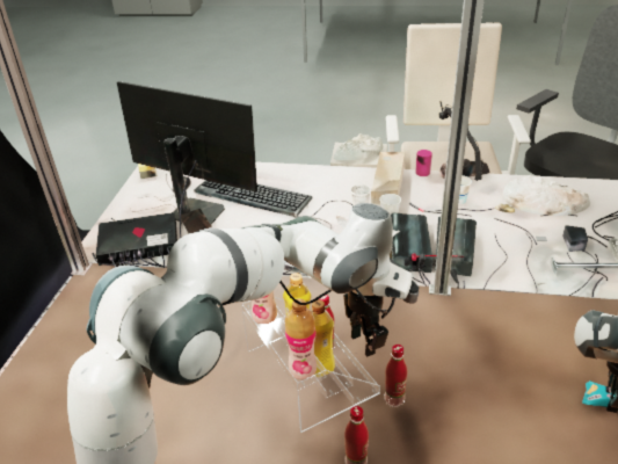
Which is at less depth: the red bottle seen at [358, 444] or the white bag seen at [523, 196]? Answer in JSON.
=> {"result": "red bottle"}
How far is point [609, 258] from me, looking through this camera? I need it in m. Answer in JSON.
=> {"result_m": 1.95}
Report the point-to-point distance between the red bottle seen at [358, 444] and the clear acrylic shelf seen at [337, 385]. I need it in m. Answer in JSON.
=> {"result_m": 0.16}
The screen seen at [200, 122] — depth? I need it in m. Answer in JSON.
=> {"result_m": 2.03}
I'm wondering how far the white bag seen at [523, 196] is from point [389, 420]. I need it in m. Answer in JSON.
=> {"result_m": 1.10}
